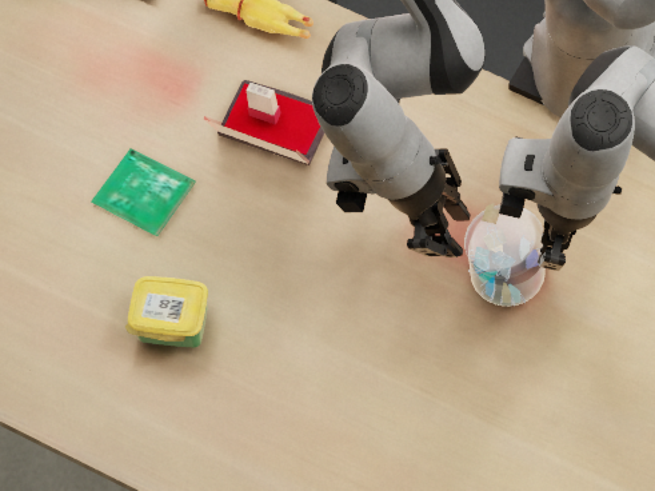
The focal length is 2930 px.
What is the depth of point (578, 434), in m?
3.52
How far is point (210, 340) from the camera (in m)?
3.59
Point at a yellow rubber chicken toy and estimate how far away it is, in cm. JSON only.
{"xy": [258, 14], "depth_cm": 376.9}
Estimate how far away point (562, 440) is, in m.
3.51
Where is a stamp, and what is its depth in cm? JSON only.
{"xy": [259, 94], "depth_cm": 366.9}
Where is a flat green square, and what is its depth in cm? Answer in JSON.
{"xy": [134, 184], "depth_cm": 369.2}
